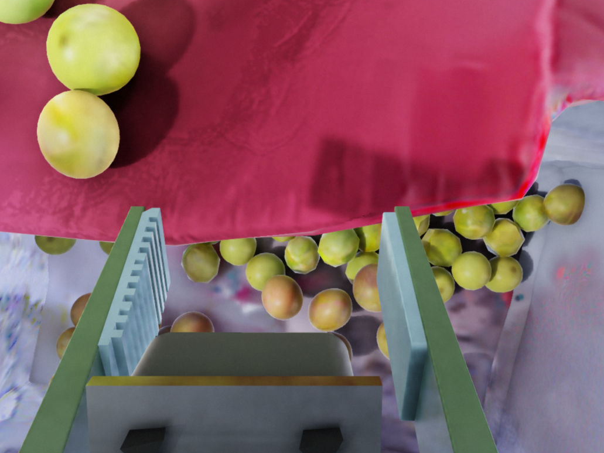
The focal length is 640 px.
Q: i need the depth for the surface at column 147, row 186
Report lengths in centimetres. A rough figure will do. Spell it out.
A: twenty-four centimetres
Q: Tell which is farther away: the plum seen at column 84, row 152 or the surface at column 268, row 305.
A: the surface at column 268, row 305
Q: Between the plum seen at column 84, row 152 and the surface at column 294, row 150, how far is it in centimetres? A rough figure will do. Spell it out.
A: seven centimetres
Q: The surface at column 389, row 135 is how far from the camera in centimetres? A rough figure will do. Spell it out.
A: twenty centimetres
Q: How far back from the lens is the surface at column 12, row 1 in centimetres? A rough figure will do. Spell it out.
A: twenty-two centimetres
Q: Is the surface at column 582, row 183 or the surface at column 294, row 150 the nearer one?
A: the surface at column 294, row 150
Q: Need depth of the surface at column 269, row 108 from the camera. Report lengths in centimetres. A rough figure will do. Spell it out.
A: twenty-two centimetres
